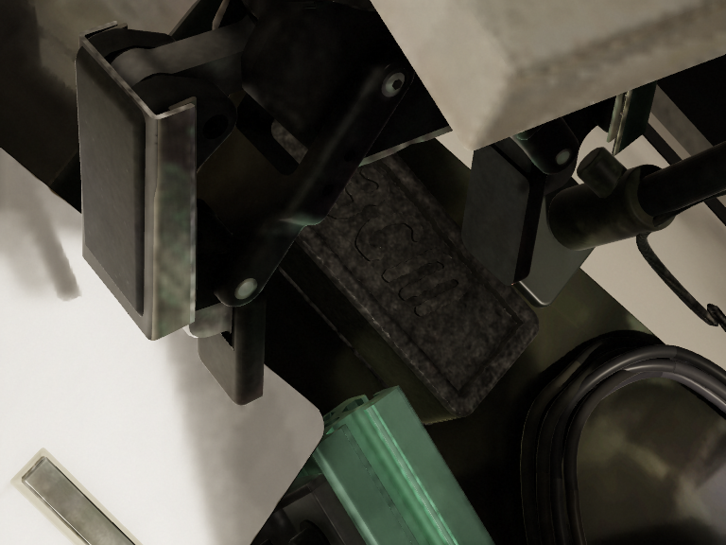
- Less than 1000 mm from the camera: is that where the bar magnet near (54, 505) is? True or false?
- True.
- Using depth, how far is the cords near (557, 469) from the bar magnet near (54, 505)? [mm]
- About 198 mm.
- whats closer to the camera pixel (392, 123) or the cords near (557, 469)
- Pixel (392, 123).
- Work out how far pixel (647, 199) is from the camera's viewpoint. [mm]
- About 579 mm.
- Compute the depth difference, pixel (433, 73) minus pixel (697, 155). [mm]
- About -319 mm.
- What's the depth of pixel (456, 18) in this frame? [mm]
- About 233 mm.
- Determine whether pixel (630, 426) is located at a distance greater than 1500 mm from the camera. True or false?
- False.
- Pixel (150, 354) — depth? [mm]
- About 494 mm.
